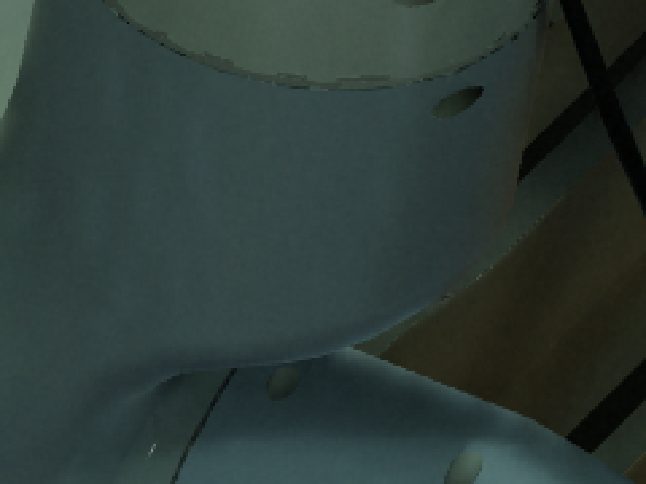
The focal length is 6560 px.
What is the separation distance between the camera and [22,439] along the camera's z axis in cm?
145.8

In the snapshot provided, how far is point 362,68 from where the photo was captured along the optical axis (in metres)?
1.362

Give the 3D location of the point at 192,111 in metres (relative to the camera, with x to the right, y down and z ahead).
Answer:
(-0.027, -0.027, 1.374)

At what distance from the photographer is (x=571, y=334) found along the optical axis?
97.94 inches

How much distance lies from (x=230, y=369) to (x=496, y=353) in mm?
896

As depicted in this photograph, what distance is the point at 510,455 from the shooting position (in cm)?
149.1

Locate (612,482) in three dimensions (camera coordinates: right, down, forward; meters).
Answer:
(0.066, 0.055, 1.502)

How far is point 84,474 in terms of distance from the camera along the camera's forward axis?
1.473 meters

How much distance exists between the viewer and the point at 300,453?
4.868ft

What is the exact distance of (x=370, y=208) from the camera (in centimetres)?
139.0

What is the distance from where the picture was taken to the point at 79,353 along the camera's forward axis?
1.433 metres

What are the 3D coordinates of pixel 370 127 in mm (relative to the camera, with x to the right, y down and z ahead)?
(10, -24, 1373)

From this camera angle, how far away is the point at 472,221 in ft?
4.648
